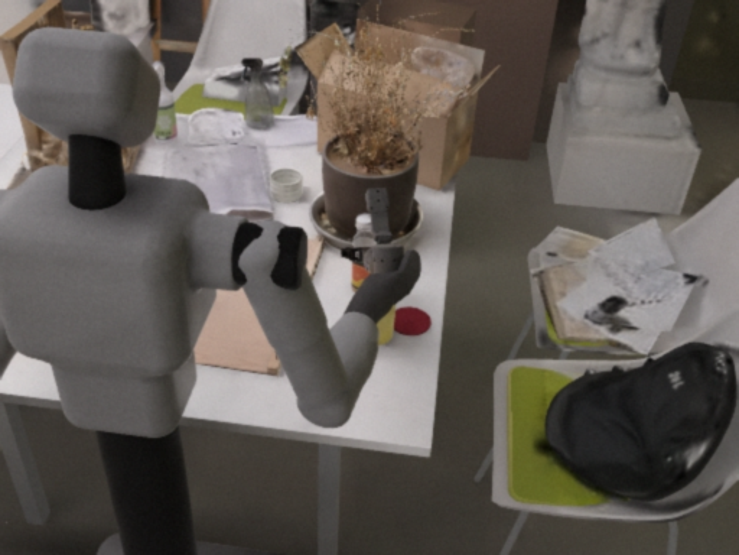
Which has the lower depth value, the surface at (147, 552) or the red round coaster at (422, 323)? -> The surface at (147, 552).
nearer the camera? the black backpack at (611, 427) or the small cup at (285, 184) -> The black backpack.
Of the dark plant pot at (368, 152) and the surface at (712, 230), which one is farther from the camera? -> The surface at (712, 230).
